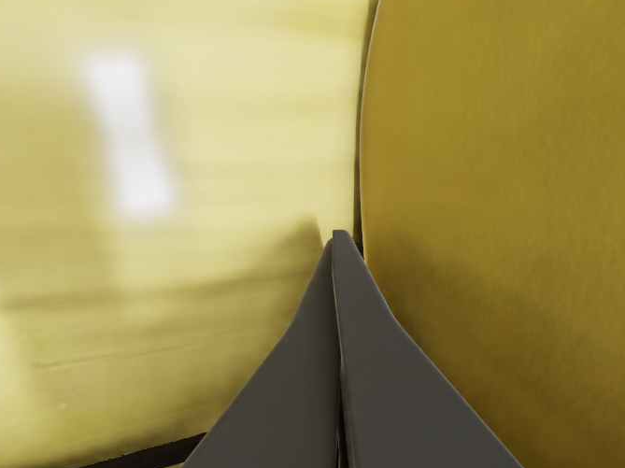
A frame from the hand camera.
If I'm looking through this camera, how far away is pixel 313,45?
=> About 94 millimeters
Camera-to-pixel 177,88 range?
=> About 85 millimeters
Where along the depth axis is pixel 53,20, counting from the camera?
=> About 75 millimeters
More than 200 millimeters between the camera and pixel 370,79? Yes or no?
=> No
